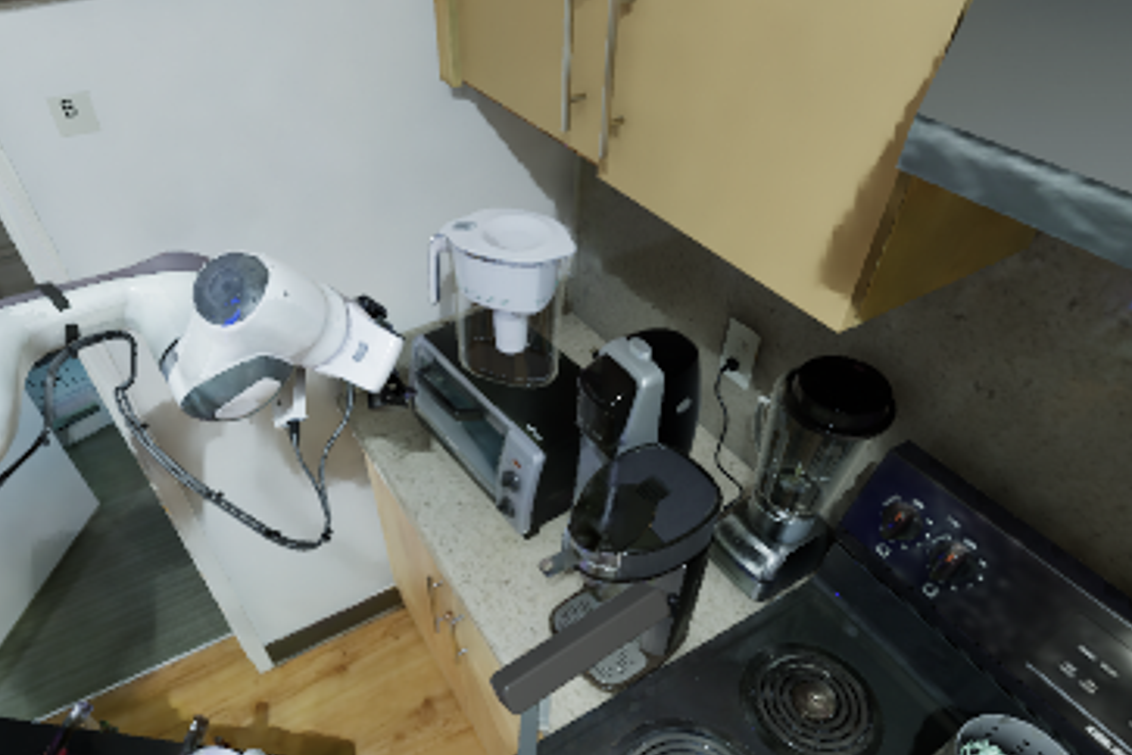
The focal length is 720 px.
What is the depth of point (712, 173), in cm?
76.4
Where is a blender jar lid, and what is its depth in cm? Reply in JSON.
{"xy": [862, 391], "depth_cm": 94.1}
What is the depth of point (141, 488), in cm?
255.3
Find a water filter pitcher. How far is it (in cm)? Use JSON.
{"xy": [522, 304], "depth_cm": 107.9}
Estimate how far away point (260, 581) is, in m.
1.805
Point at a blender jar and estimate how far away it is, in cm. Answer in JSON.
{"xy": [796, 466], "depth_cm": 99.9}
